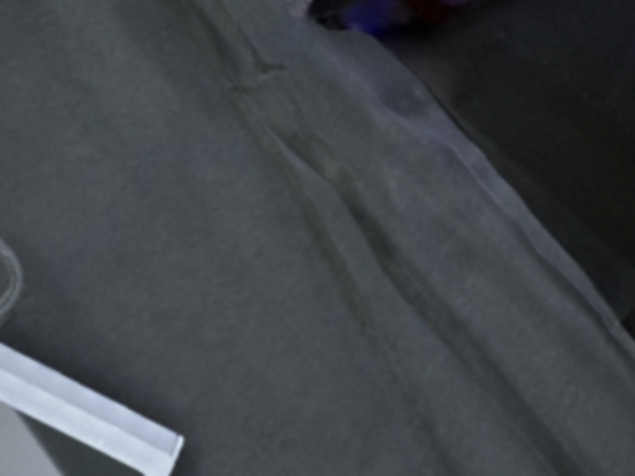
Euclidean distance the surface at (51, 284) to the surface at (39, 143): 56 millimeters
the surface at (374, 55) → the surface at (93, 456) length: 220 millimeters
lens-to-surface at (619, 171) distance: 436 millimeters
